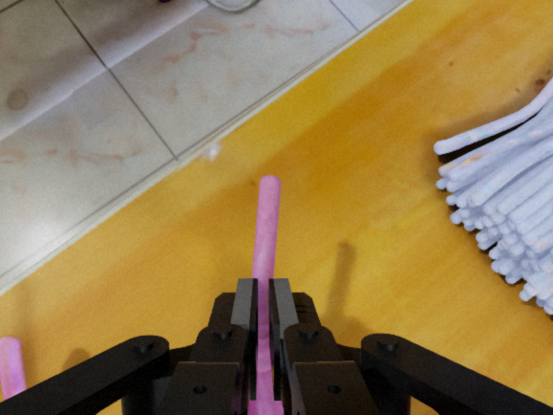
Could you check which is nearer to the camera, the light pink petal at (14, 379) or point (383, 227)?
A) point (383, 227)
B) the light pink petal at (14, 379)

B) the light pink petal at (14, 379)

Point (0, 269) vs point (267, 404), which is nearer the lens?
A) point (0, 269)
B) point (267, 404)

B) point (267, 404)

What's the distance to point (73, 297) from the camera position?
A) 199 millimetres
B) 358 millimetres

A) 199 millimetres

